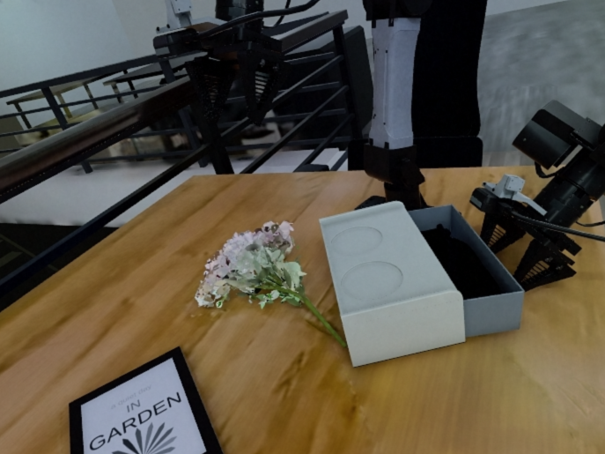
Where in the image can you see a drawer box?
[360,245]

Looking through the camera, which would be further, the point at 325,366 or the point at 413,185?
the point at 413,185

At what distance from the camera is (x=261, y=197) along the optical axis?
3.417 feet

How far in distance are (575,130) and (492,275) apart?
0.21 meters

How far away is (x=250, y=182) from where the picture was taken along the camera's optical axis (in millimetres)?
1148

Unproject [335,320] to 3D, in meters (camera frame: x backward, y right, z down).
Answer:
(-0.610, 0.047, 0.133)

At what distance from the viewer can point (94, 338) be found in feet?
2.31

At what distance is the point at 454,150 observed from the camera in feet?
4.63

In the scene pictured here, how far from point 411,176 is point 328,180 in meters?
0.35

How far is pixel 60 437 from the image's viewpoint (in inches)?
21.32

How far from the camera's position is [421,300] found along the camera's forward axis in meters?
0.48

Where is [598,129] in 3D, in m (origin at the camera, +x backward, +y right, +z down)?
(-0.528, 0.369, -0.122)

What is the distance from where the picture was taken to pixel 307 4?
17.94 inches

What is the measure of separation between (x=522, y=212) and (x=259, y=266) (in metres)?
0.38

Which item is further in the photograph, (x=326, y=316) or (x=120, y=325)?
(x=120, y=325)

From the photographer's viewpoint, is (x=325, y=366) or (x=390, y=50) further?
(x=390, y=50)

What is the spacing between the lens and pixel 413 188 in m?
0.75

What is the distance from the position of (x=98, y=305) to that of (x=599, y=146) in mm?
809
